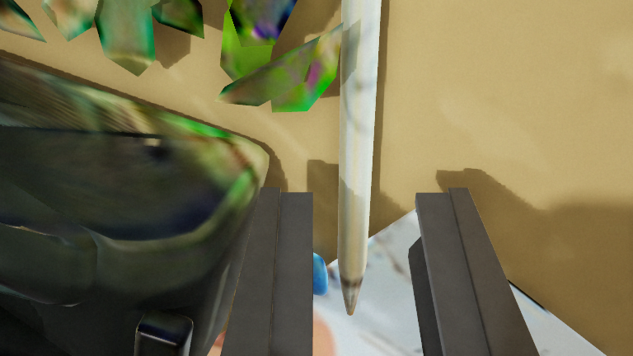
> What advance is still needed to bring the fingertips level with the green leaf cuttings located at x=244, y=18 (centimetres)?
0.7cm
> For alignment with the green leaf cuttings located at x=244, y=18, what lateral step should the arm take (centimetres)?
2.5cm to the left
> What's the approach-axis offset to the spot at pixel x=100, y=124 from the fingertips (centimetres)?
2.1cm
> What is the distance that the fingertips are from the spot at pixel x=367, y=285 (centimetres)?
4.6cm
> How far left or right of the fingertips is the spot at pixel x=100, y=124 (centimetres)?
6.5cm to the left
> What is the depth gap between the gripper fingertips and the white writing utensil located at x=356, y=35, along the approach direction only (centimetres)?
1.3cm
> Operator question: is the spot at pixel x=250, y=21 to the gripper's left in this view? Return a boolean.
True
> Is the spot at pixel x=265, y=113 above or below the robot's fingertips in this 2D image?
Above
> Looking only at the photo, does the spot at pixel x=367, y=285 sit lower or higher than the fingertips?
Lower
